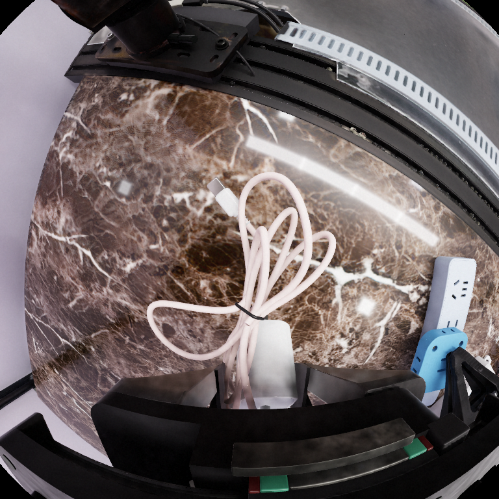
Find the offset of point 461,238 from the fingertip point, expressed in the gripper frame. I need it in metres.
0.219 m to the right, then 0.081 m up, then 0.054 m forward
To grab the slim power strip @ 455,285, do I steer left or right?
right
Point 449,89: offset from the fingertips, in the hand frame? I need it in metres.
0.230 m to the right, then 0.257 m up, then 0.025 m forward
